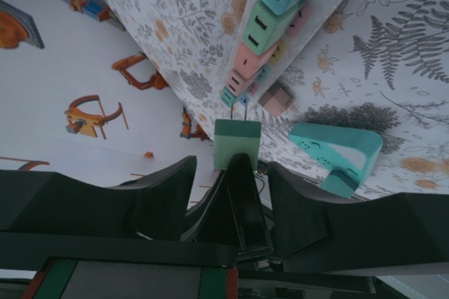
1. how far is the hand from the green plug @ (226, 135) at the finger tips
0.7 inches.
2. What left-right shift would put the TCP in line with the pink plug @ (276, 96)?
2.5 inches to the right.
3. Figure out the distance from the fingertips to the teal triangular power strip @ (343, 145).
6.5 inches.
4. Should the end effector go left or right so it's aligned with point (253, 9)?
Right.
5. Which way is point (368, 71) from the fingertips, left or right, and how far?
5.6 inches to the right.
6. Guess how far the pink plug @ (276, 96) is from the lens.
10.7 inches.
